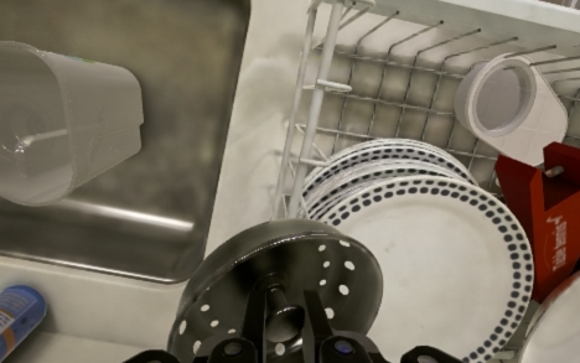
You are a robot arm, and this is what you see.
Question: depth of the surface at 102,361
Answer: 406 millimetres

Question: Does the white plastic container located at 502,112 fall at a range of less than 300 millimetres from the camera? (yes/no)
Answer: no

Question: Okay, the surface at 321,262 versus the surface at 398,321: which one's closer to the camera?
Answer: the surface at 321,262

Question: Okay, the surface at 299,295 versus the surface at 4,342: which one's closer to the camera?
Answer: the surface at 299,295

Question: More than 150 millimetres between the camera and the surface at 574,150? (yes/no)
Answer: yes

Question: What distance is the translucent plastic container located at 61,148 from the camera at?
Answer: 372 millimetres

